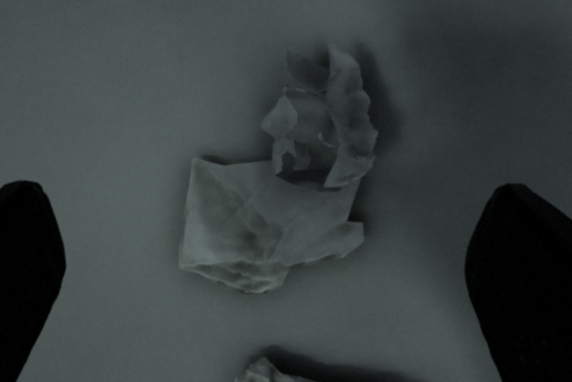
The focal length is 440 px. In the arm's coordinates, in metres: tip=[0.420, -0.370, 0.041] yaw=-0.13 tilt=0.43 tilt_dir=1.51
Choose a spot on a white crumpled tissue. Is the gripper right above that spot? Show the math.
White crumpled tissue: at (305, 149)
Where the gripper would land: (278, 168)
Offset right in the picture ≈ 0.008 m
Offset up in the picture ≈ 0.006 m
Picture right, in the arm's axes = (cos(yaw), sin(yaw)) = (cos(-0.13), sin(-0.13)) = (0.992, -0.130)
Picture up, in the arm's axes = (-sin(yaw), cos(yaw)) = (0.130, 0.992)
Move = offset right * picture right + offset up * picture up = 0.008 * (0.992, -0.130) + 0.006 * (0.130, 0.992) = (0.009, 0.005) m
Goal = tip + move = (0.420, -0.370) + (0.009, 0.005) = (0.429, -0.365) m
Length of the move = sqrt(0.009^2 + 0.005^2) = 0.010 m
Lined up (within 0.02 m)? 0.010 < 0.02, so yes
